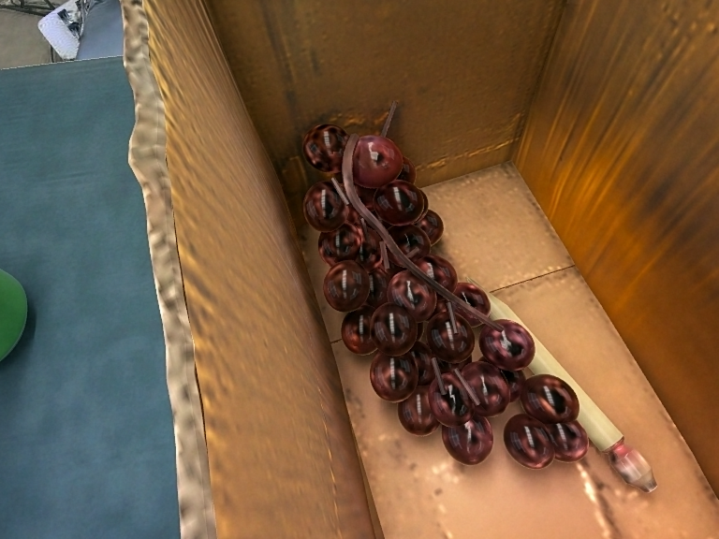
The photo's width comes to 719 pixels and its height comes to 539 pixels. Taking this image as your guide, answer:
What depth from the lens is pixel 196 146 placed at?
8.7cm

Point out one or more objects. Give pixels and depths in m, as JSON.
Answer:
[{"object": "dark red grapes", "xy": [387, 264], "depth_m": 0.173}]

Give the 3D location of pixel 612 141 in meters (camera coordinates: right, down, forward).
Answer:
(0.088, -0.045, 0.166)

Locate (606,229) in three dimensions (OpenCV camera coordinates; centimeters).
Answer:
(9.6, -1.6, 18.5)

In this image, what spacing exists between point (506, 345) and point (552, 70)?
4.31 inches

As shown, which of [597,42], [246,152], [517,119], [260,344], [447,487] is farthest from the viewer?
[517,119]

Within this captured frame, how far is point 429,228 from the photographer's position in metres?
0.208

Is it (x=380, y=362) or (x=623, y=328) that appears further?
(x=623, y=328)

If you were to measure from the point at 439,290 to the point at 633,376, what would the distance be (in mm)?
93

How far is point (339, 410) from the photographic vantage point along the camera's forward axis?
17.3 centimetres

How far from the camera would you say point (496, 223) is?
229mm

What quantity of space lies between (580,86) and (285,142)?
11.2 cm

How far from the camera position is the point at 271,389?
0.082 m

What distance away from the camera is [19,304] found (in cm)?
22.2

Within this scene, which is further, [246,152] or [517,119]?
[517,119]

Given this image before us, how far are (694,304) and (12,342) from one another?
0.276 meters

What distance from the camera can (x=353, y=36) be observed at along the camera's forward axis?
0.157 metres

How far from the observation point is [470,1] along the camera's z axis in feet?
0.517
